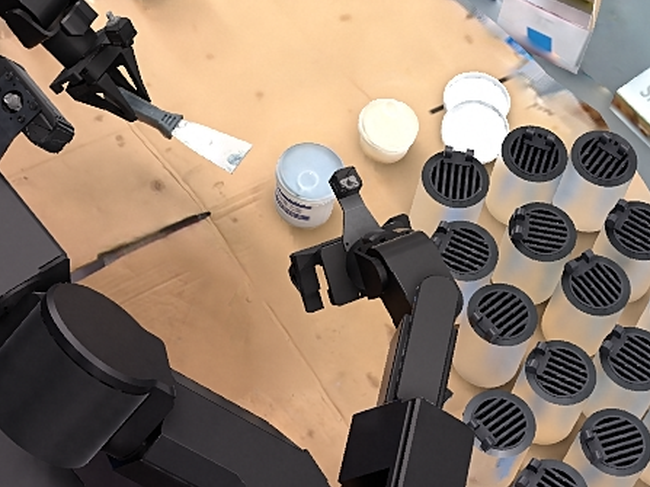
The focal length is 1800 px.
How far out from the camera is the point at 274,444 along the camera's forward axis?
1585 mm

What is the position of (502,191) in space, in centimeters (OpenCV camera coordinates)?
(22.0, -6.5, 223.1)

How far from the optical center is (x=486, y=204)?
2.29m

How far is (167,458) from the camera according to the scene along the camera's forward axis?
1520 millimetres

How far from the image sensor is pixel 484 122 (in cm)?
233.4

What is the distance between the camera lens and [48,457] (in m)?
1.48

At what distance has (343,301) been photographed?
1.91 m

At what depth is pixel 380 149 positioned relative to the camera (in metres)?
2.27

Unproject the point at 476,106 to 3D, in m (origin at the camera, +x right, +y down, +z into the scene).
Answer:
(0.197, -0.178, 2.340)

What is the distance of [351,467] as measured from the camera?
1.71 m
